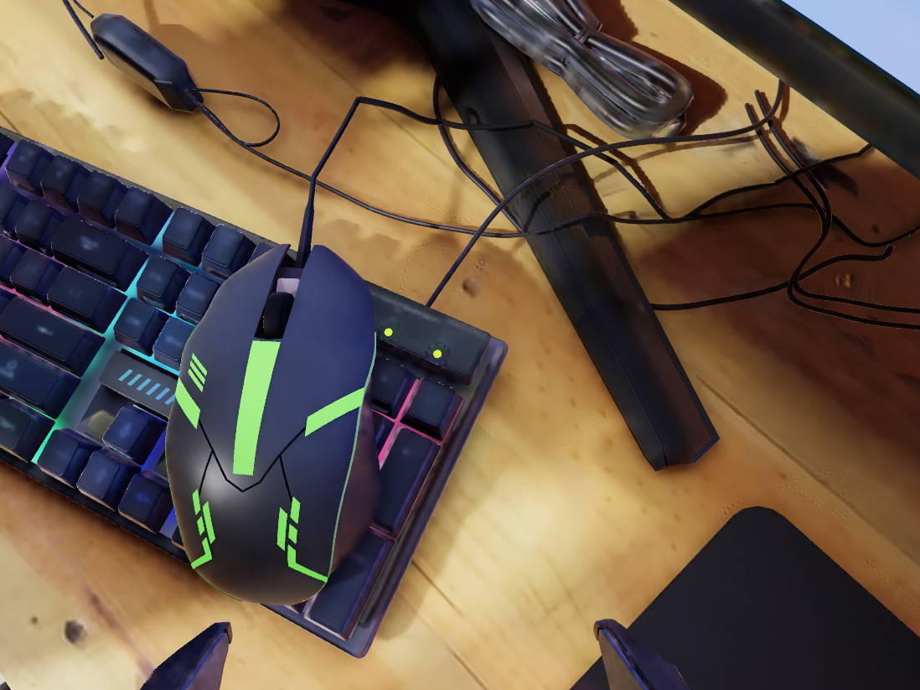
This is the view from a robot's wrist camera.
Prompt: In the wrist view, how should the gripper be shifted to sit in line with the black gaming mouse at <302, 376>? Answer in a sentence.
Response: The in-plane displacement between the gripper axis and the black gaming mouse at <302, 376> amounts to 0.033 m to the left and 0.032 m up.

Prompt: In the wrist view, how should the gripper be shifted to sit in line with the mouse cord at <308, 219>? Answer in a sentence.
Response: The in-plane displacement between the gripper axis and the mouse cord at <308, 219> amounts to 0.037 m to the left and 0.068 m up.

Prompt: In the wrist view, how should the gripper be shifted to sit in line with the surface at <449, 81>? Answer in a sentence.
Response: The in-plane displacement between the gripper axis and the surface at <449, 81> amounts to 0.018 m to the right and 0.115 m up.

Prompt: In the wrist view, how should the gripper be shifted to sit in line with the black inline cable controller at <105, 33>? Answer in a sentence.
Response: The in-plane displacement between the gripper axis and the black inline cable controller at <105, 33> amounts to 0.146 m to the left and 0.136 m up.

Prompt: How far does the hand need to go straight ahead to be even with the surface at <854, 581>? Answer in a sentence.
Response: The approach-axis offset between the TCP and the surface at <854, 581> is 0.061 m.

Prompt: how far is the surface at <27, 467> away from the gripper tips
Reply in plain English.
Response: Straight-line range from the fingertips to the surface at <27, 467>: 0.183 m.

Prompt: Is the target, the surface at <854, 581>, left or right of where the fingers are? Answer in a sentence.
Response: Relative to the end effector, the surface at <854, 581> falls on the right.

Prompt: Please estimate how far the black inline cable controller at <105, 33> lies ahead of the gripper tips along its pointing axis. Answer in a sentence.
Response: The remaining forward travel before the fingers are even with the black inline cable controller at <105, 33> is 0.230 m.

